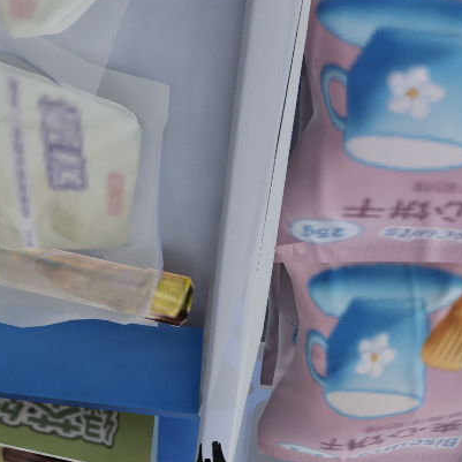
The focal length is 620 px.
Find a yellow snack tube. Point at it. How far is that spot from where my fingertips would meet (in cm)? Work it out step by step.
Where the fingertips would meet: at (210, 437), depth ≈ 15.0 cm
Yellow snack tube: at (166, 298), depth ≈ 30.3 cm
Forward = object depth - fingertip depth = 30.3 - 15.0 = 15.3 cm
Right of the fingertips ≈ -1.7 cm
Down from the fingertips ≈ -2.6 cm
Straight-line distance = √(forward² + right² + down²) = √(15.3² + (-1.7)² + (-2.6)²) = 15.6 cm
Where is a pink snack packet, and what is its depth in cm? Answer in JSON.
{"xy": [402, 384], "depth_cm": 20.9}
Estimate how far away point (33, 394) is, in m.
0.29
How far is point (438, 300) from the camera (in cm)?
20.4
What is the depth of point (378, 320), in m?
0.20
